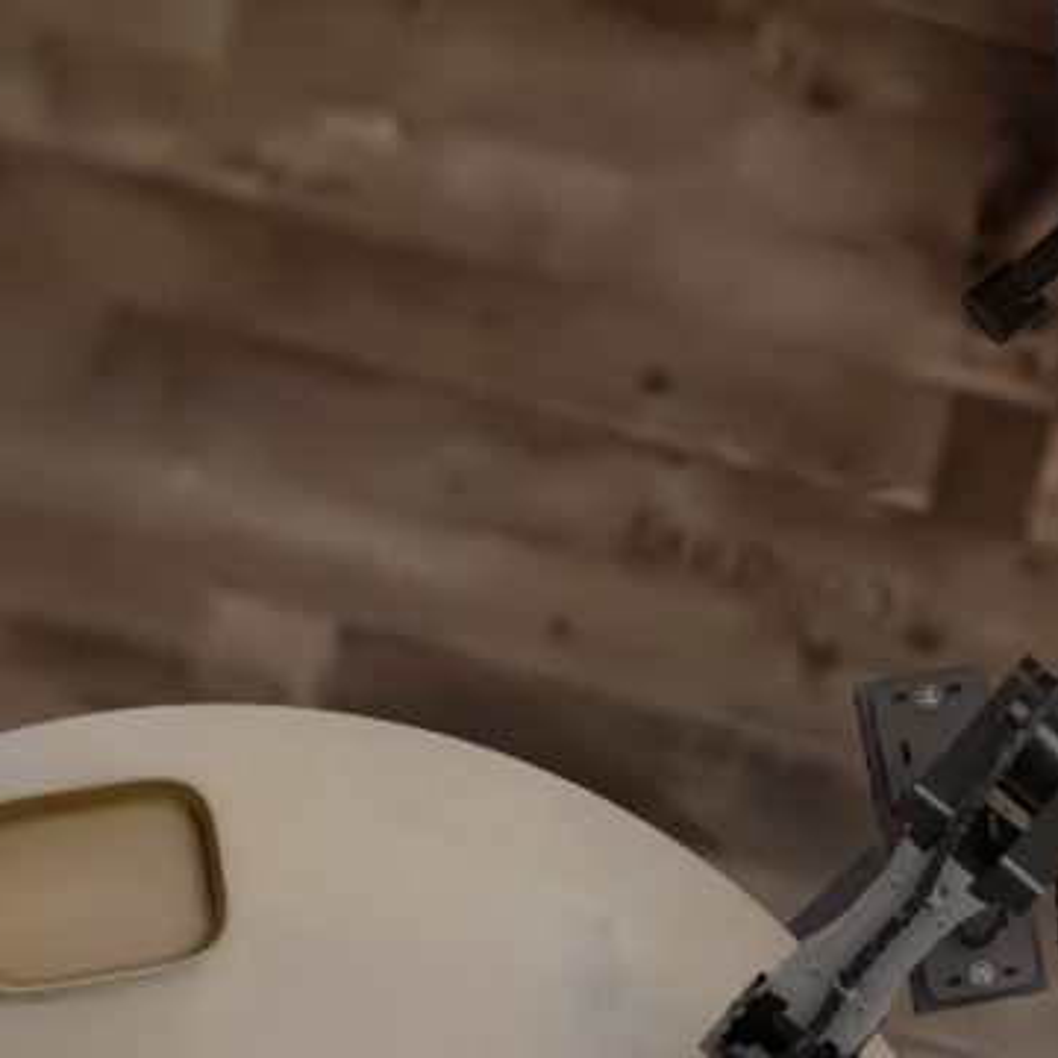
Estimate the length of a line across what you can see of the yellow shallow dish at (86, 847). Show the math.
Physical span: about 12.4 cm
Opposite edges: (71, 784), (103, 981)
Span in pixels = sqrt((103 - 71)^2 + (981 - 784)^2) = 200 px
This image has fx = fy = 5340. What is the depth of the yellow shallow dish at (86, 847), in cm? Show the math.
Distance from the camera = focal length * physical span / span in pixels = 5340 * 12.4 / 200 = 331.1 cm
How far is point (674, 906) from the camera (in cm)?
332.0
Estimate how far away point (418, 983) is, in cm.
329.6
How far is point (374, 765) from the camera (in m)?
3.319
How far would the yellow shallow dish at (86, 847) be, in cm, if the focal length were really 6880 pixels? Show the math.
Distance from the camera = focal length * physical span / span in pixels = 6880 * 12.4 / 200 = 426.6 cm
